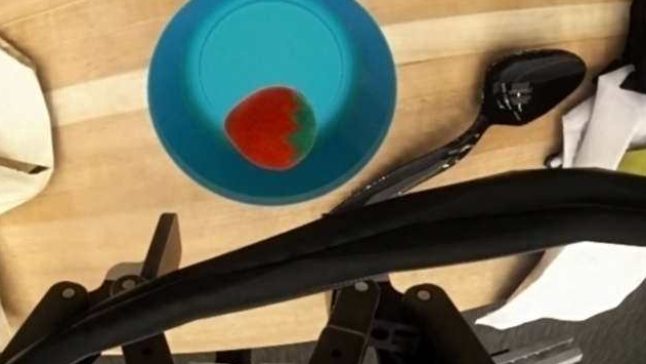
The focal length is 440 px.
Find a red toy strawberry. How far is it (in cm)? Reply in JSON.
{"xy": [264, 125], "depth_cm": 21.1}
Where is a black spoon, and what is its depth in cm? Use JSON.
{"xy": [523, 81], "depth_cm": 26.4}
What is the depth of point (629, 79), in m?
0.239
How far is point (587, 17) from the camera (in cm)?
24.9
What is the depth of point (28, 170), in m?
0.298
